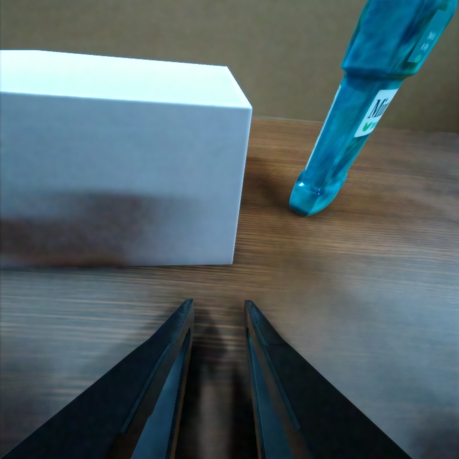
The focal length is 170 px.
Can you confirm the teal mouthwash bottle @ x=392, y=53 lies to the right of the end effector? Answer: Yes
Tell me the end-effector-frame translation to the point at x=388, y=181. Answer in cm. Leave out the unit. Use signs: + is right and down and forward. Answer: [21.4, -5.7, 15.3]
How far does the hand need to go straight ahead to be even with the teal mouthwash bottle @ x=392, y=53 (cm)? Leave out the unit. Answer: 2.9
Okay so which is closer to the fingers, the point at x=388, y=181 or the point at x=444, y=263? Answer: point at x=444, y=263
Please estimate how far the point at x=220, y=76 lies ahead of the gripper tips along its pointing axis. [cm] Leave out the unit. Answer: 6.2
